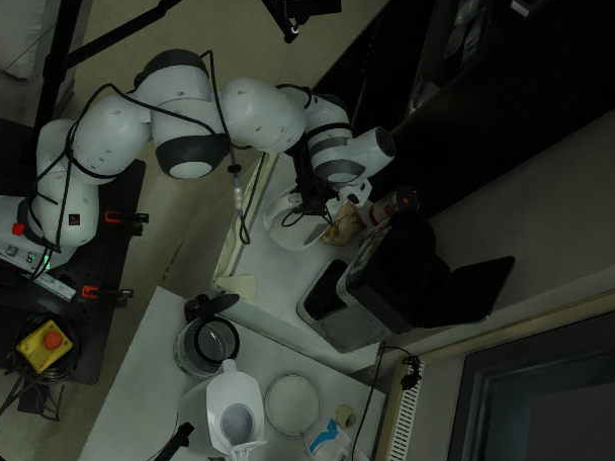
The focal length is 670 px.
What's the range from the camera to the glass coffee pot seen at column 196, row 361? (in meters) 1.65
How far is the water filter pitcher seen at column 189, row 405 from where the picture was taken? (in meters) 1.61
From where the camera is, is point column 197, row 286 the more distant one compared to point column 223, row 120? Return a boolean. true
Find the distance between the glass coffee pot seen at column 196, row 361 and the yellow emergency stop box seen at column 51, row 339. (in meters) 0.36
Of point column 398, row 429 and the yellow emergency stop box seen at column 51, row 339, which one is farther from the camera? point column 398, row 429
